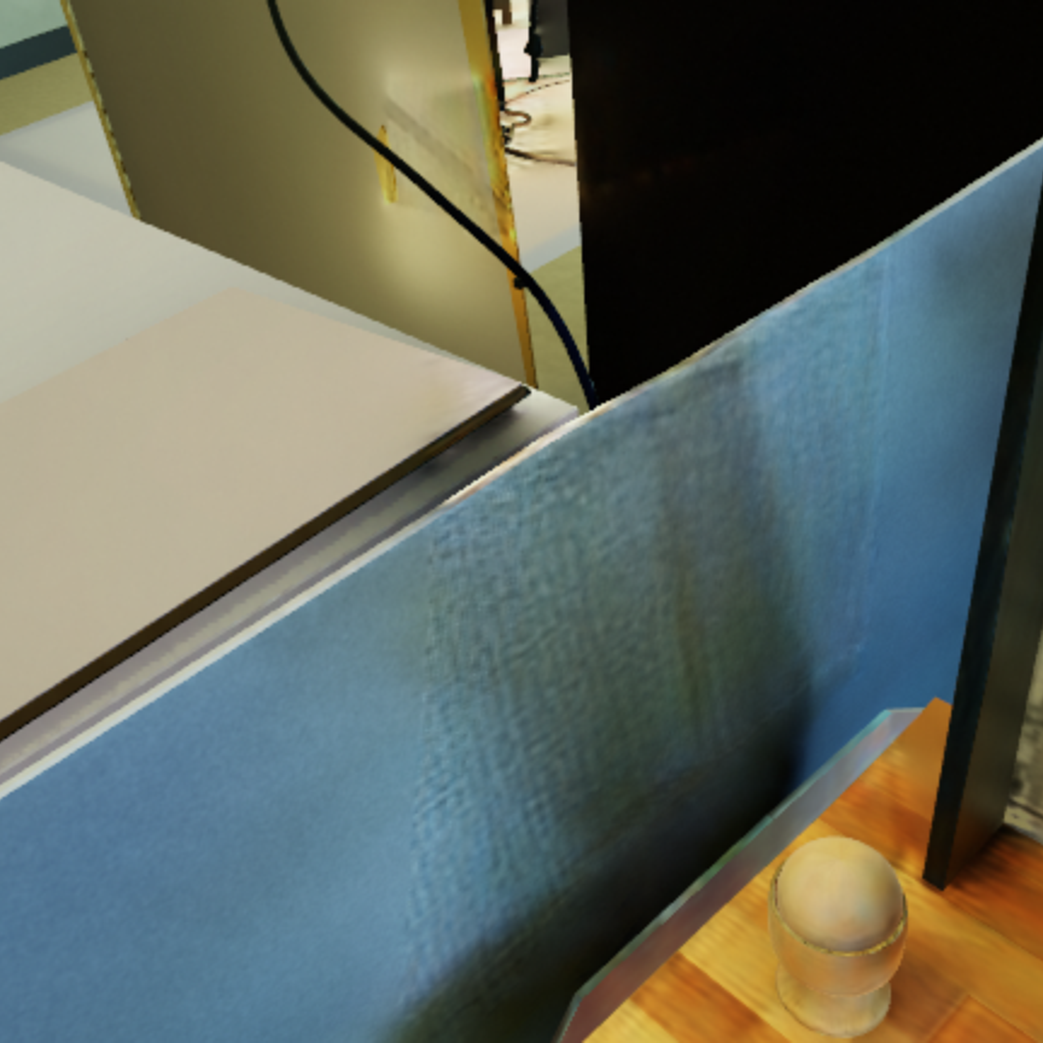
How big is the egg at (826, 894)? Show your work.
Real size ≈ 4.1 cm
Edge pixels: (777, 894), (902, 894)
Size in the image = 902 − 777 = 125 px
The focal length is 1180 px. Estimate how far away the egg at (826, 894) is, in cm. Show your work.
Distance = focal length × real size / size in the image = 1180 × 4.1 / 125 = 38.7 cm
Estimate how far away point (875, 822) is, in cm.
50.5
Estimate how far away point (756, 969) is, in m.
0.462
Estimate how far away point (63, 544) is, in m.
0.464
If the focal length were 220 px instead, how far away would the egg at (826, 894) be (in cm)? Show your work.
Distance = focal length × real size / size in the image = 220 × 4.1 / 125 = 7.2 cm
